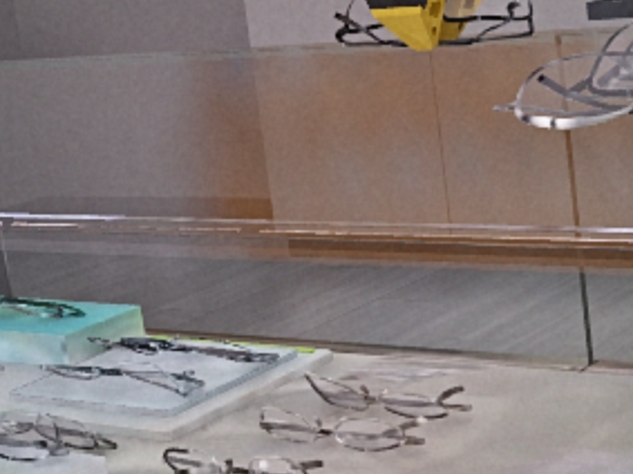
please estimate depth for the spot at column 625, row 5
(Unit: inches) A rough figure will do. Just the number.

45

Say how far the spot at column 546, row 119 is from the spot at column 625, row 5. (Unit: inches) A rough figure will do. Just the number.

18

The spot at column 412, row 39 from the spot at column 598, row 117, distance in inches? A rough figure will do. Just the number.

13

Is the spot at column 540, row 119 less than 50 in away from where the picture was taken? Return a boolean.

True

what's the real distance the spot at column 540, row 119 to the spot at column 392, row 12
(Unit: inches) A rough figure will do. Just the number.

12

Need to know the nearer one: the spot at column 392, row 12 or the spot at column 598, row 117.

spot at column 598, row 117

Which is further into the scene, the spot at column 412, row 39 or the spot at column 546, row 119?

spot at column 412, row 39

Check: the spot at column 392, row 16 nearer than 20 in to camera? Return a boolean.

False

